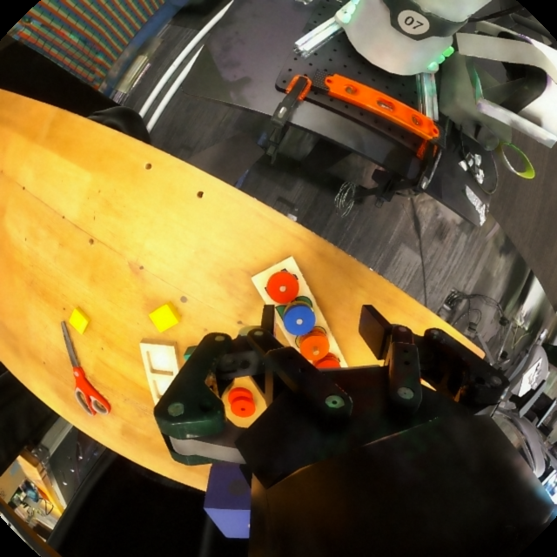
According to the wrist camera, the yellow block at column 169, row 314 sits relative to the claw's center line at 5.6 cm down.
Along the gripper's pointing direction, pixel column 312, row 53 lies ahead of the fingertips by 21.7 cm.
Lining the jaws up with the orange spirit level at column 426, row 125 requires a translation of 20.7 cm to the right and 21.0 cm up.
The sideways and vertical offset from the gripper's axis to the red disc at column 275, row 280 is 2.7 cm to the left and 1.3 cm down.
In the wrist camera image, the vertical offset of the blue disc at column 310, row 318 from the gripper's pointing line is 5.3 cm down.
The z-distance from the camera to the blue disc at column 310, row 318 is 28.1 cm.
